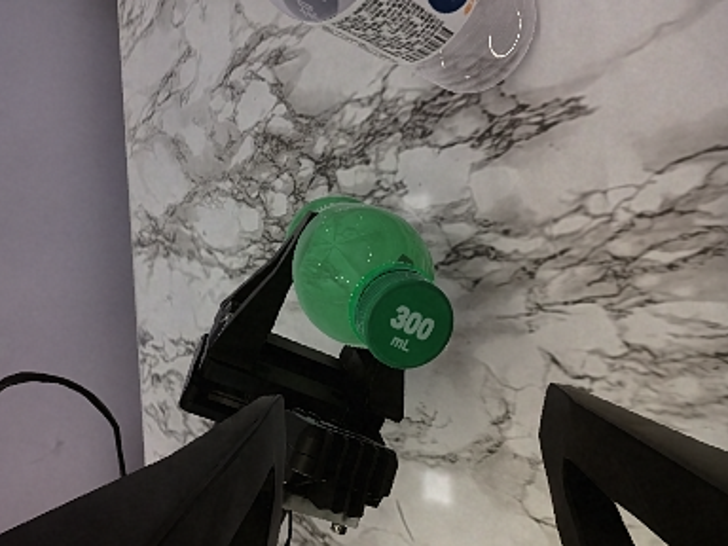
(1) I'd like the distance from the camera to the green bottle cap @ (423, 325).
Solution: Roughly 151 millimeters
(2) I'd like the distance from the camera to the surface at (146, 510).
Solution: Roughly 44 millimeters
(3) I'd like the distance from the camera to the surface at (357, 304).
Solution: Roughly 160 millimeters
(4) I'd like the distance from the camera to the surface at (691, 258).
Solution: Roughly 231 millimeters
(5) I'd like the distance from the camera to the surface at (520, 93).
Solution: Roughly 279 millimeters
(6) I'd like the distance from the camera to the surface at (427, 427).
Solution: Roughly 330 millimeters
